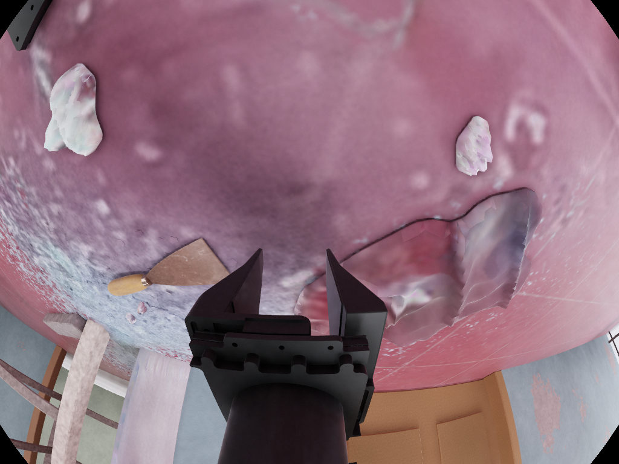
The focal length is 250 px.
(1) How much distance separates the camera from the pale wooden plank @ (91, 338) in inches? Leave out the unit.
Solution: 16.9
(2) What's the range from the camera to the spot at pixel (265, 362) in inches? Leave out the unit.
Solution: 3.9
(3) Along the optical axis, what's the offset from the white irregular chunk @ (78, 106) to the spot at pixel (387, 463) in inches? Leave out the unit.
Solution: 14.2
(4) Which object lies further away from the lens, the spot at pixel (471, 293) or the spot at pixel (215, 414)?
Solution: spot at pixel (215, 414)
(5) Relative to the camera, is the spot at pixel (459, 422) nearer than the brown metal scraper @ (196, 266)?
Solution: No
